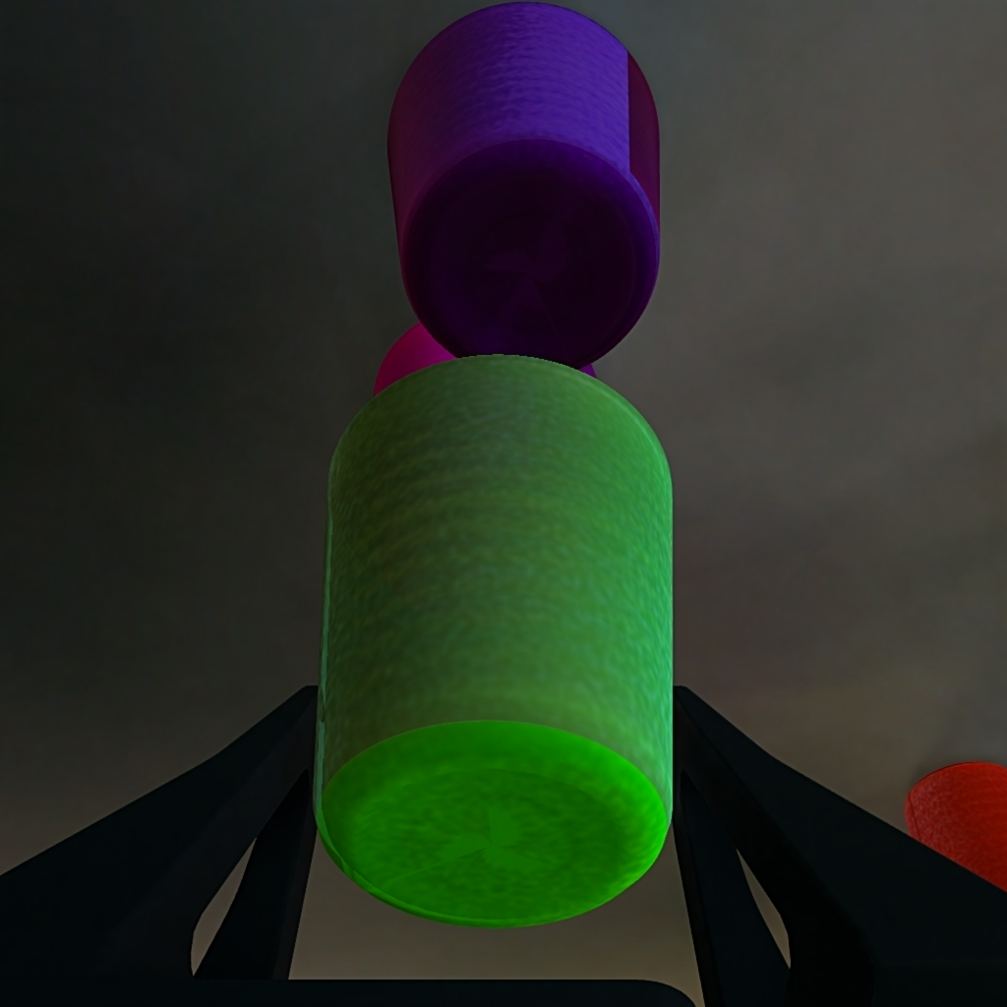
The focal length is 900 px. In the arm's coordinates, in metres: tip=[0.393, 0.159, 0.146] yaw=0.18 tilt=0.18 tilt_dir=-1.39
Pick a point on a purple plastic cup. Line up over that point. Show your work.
Purple plastic cup: at (553, 185)
Spot straight below the gripper: (497, 401)
Offset right in the picture ≈ 0.011 m
Offset up in the picture ≈ 0.068 m
Picture right, in the arm's axes = (cos(yaw), sin(yaw)) = (cos(0.18), sin(0.18)) = (0.984, 0.179)
Picture up, in the arm's axes = (-sin(yaw), cos(yaw)) = (-0.179, 0.984)
Move = offset right * picture right + offset up * picture up = 0.011 * (0.984, 0.179) + 0.068 * (-0.179, 0.984) = (-0.001, 0.069) m
Target = tip + move = (0.393, 0.159) + (-0.001, 0.069) = (0.392, 0.228) m
Length of the move = sqrt((-0.001)^2 + 0.069^2) = 0.069 m
Lined up already (within 0.02 m)? 0.069 >= 0.02, so no
